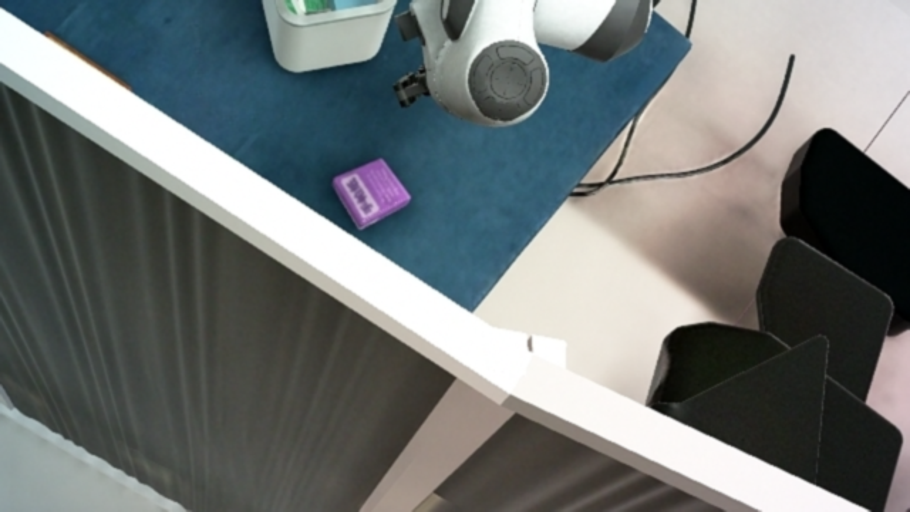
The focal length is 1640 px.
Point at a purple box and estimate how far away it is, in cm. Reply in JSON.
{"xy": [371, 194], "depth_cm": 191.7}
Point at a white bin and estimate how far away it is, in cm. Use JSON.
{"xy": [361, 32], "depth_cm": 187.8}
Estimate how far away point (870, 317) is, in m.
2.297
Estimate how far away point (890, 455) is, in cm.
221.0
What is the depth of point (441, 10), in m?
1.485
